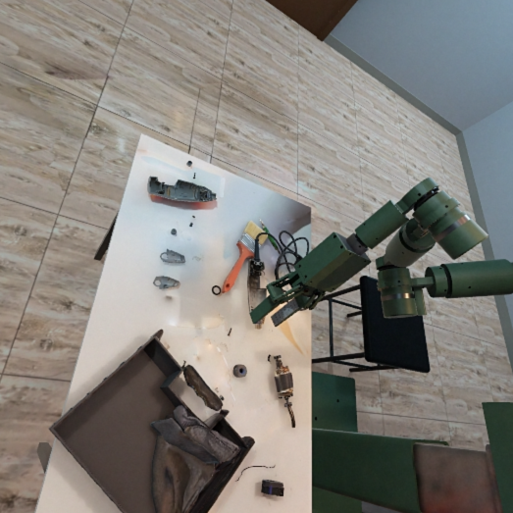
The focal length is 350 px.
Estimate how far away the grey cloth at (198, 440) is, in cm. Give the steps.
Actual size ≈ 12.4 cm
Endpoints: (167, 418), (225, 460)
Size in the image = √((225 − 167)² + (460 − 418)²) = 72 px
Depth = focal length × actual size ÷ size in the image = 350 × 12.4 ÷ 72 = 60.3 cm
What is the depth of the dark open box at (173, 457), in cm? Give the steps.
Actual size ≈ 27.7 cm
Endpoints: (104, 378), (214, 503)
Size in the image = √((214 − 104)² + (503 − 378)²) = 167 px
Depth = focal length × actual size ÷ size in the image = 350 × 27.7 ÷ 167 = 58.1 cm
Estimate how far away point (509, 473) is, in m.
0.603
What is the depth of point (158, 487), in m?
0.574
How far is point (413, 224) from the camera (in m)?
0.594
